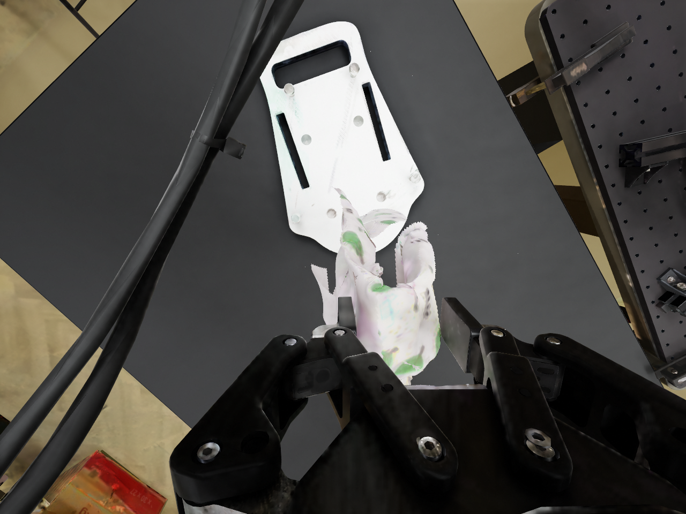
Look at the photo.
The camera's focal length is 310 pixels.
[request] From where this photo was taken, how far away is the white cloth at (405, 306)? Tell me briefly.
[reply] The camera is separated from the white cloth at (405, 306) by 14.0 cm.
[request] Does point (536, 459) sit beyond the 4 cm mark from the camera?
[reply] yes
[request] From this vantage point, how far off is point (486, 361)? Tell me briefly.
[reply] Point (486, 361) lies at roughly 10.4 cm from the camera.
[request] Of the two, point (611, 383) and point (567, 48), which one is farther back? Tell me briefly.
[reply] Between point (611, 383) and point (567, 48), the one lying at greater depth is point (567, 48).
[request] depth of point (279, 93)
Tell me briefly.
[reply] From the lens, point (279, 93) is about 37.4 cm away.
[request] What's the distance to point (607, 355) from the camera position? Tell me briefly.
[reply] In this image, the depth of point (607, 355) is roughly 51.1 cm.
[request] Find the depth of point (252, 184). Tell me briefly.
[reply] The camera is separated from point (252, 184) by 42.1 cm.
